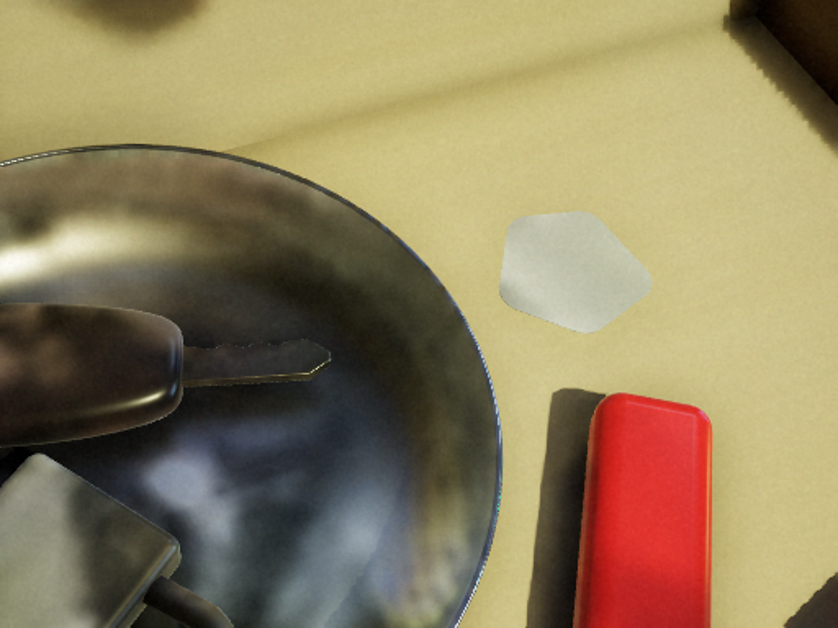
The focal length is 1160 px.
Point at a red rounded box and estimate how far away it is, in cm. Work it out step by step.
Location: (648, 579)
Opposite edges: (582, 510), (711, 511)
Size in the image = √((711 − 582)² + (511 − 510)²) = 129 px
Real size ≈ 2.2 cm
Distance = focal length × real size ÷ size in the image = 1160 × 2.2 ÷ 129 = 19.8 cm
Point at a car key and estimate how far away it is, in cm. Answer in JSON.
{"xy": [77, 391], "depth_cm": 20.3}
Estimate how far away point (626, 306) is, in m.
0.241
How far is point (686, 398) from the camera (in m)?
0.231
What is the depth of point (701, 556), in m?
0.195
